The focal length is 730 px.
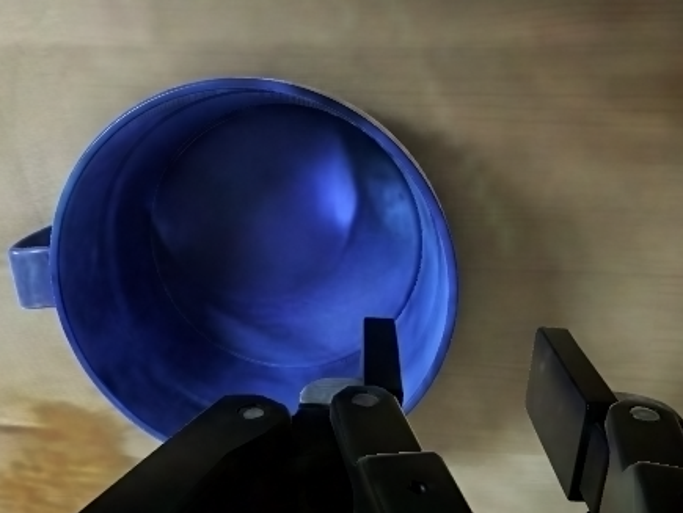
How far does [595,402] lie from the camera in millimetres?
131

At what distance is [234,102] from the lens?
0.22m

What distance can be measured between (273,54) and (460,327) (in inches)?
4.12

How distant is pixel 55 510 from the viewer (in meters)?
0.28

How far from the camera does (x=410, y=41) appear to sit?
0.22 metres

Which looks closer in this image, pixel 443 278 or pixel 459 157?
pixel 443 278

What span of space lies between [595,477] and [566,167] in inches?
4.60

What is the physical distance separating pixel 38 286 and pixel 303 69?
99 mm

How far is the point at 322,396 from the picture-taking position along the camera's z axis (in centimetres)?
13.3

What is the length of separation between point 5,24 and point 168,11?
0.170ft

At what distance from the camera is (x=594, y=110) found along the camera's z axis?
0.21 metres

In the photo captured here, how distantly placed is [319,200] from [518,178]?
0.203 feet

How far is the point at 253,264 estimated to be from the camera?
23.7 centimetres

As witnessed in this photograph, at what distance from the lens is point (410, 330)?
0.738ft

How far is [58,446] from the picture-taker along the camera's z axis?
10.59 inches

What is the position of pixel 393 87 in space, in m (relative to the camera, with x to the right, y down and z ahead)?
(0.016, -0.051, 0.220)

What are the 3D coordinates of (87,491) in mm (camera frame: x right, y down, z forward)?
(-96, 89, 273)

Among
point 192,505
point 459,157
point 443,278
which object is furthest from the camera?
point 459,157

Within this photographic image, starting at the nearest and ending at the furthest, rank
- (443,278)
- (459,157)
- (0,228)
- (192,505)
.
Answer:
(192,505)
(443,278)
(459,157)
(0,228)

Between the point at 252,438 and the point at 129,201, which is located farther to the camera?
the point at 129,201

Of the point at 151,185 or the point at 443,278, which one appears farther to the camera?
the point at 151,185

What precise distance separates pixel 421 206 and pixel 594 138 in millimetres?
55

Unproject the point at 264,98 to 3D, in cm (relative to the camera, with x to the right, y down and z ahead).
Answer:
(-2.2, -4.6, 21.4)
